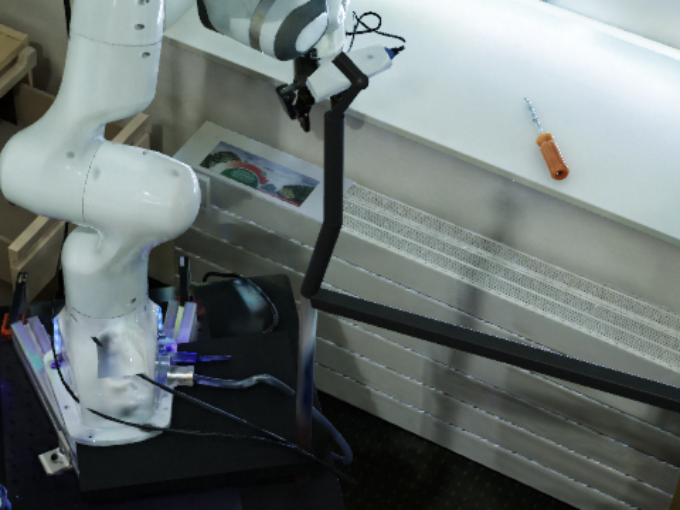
Please compare the orange screwdriver near column 553, row 160 and the spot at column 0, row 434 and say which is nearer to the camera.
spot at column 0, row 434
How far into the scene is the spot at column 282, row 9, counting from the camera? Answer in m.
2.3
depth of the spot at column 166, row 131
Answer in m.
3.0
How far off is the spot at column 173, row 105 from whoever took this picture? Answer in m.
2.9
Please determine how far apart the spot at column 282, row 9 and the orange screwdriver near column 553, row 160 are. Answer in m.
0.6
i need the depth for the spot at column 615, row 444
Answer in m.
2.7
Distance between the spot at column 0, row 434 and the spot at column 615, row 444 please
Answer in m.
1.1
